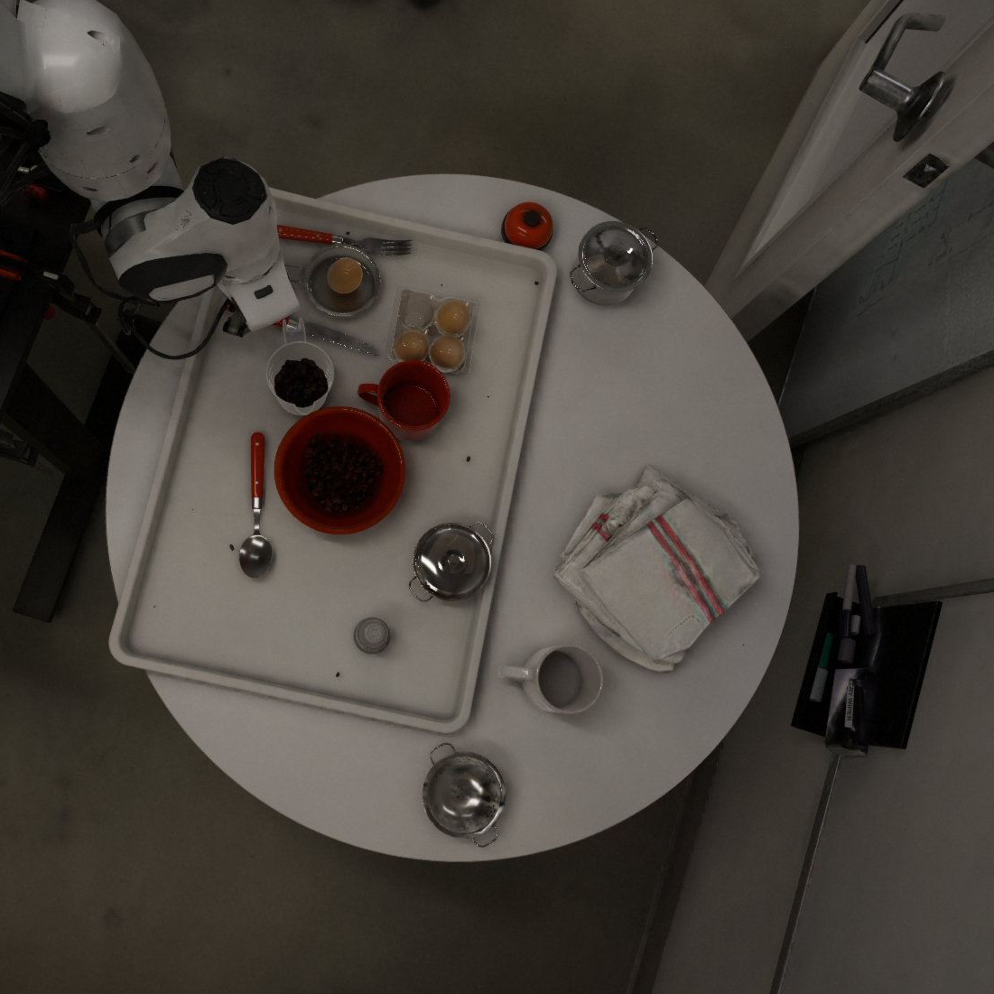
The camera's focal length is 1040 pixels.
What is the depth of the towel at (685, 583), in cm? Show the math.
Real size: about 16.3 cm
Opposite edges: (625, 523), (718, 616)
Size in the image = sqrt((718 - 625)^2 + (616 - 523)^2) = 132 px
Depth = focal length * real size / size in the image = 1040 * 16.3 / 132 = 128.4 cm
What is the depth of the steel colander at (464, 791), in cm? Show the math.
Real size: about 10.1 cm
Opposite edges: (454, 837), (473, 753)
Size in the image = sqrt((473 - 454)^2 + (837 - 753)^2) = 86 px
Depth = focal length * real size / size in the image = 1040 * 10.1 / 86 = 122.1 cm
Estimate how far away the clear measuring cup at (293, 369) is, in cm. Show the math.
Real size: about 8.3 cm
Opposite edges: (269, 387), (322, 349)
Size in the image = sqrt((322 - 269)^2 + (387 - 349)^2) = 65 px
Depth = focal length * real size / size in the image = 1040 * 8.3 / 65 = 132.8 cm
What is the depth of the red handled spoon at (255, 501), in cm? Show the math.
Real size: about 18.7 cm
Opposite edges: (255, 432), (255, 577)
Size in the image = 577 - 432 = 145 px
Depth = focal length * real size / size in the image = 1040 * 18.7 / 145 = 134.1 cm
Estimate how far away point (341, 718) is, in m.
1.298
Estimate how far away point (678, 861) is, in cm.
196.0
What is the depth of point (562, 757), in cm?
131.1
